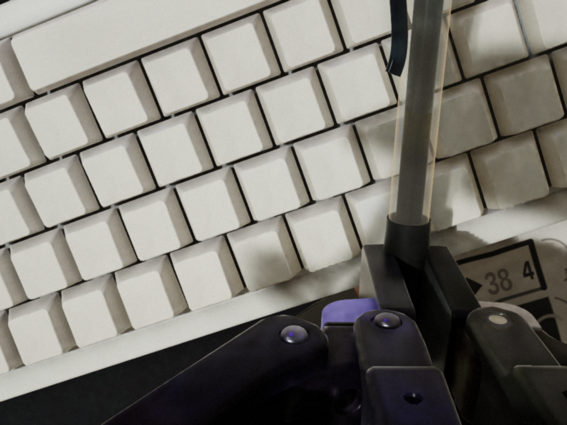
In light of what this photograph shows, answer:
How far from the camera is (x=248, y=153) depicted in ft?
0.62

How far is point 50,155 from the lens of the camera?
0.19 meters

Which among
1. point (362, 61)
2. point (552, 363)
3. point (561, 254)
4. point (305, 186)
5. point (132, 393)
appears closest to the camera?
point (552, 363)

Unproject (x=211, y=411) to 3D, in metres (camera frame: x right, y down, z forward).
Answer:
(-0.011, 0.030, 0.098)

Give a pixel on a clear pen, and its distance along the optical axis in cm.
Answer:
[418,40], 14.1 cm

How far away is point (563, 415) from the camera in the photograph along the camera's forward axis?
91 mm

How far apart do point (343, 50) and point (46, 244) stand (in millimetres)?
107

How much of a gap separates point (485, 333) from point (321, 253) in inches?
2.99

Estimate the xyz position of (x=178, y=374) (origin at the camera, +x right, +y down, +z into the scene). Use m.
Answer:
(-0.017, 0.027, 0.106)

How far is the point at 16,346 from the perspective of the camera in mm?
205

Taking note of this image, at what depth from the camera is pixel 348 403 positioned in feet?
0.41

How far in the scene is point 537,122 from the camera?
0.590 feet

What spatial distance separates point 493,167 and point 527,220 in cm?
2.2

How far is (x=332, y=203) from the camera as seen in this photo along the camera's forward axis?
0.629 feet

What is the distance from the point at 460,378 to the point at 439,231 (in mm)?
71

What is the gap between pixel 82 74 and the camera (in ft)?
0.62

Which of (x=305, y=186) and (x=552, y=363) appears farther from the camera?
(x=305, y=186)

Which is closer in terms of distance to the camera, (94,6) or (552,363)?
(552,363)
